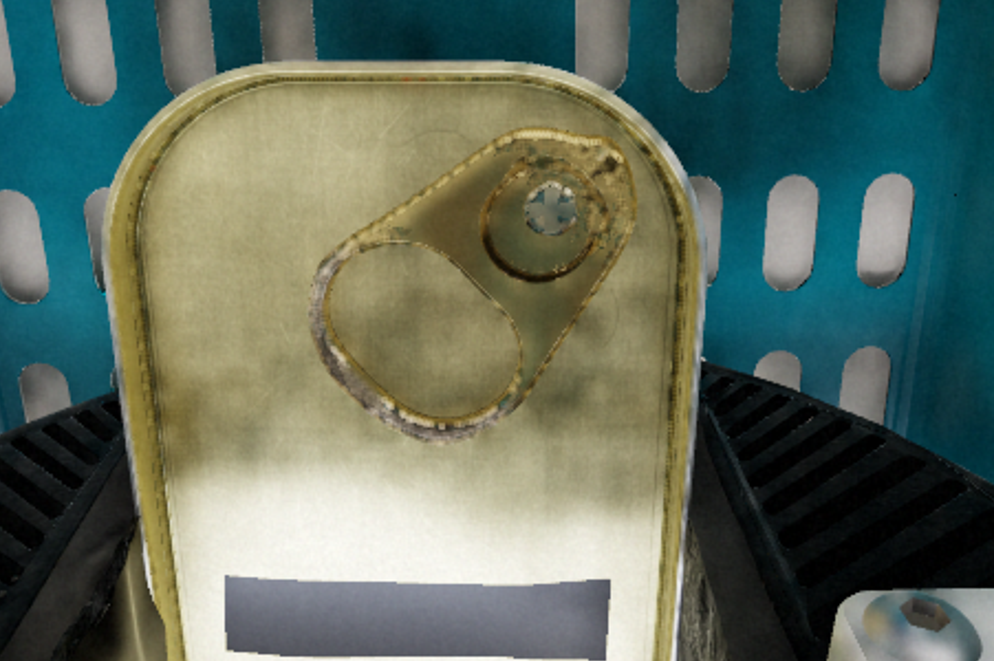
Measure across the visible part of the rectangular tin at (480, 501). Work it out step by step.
True size ≈ 5.6 cm
Edge pixels: (134, 501), (689, 501)
Apparent size = 689 − 134 = 555 px
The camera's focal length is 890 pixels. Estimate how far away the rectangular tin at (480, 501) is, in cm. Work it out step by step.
Depth = focal length × true size ÷ apparent size = 890 × 5.6 ÷ 555 = 9.0 cm
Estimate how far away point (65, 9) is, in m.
0.160
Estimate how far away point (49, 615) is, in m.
0.078
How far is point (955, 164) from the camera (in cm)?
16.3
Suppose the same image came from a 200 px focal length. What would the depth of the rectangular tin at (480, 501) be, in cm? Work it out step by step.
Depth = focal length × true size ÷ apparent size = 200 × 5.6 ÷ 555 = 2.0 cm
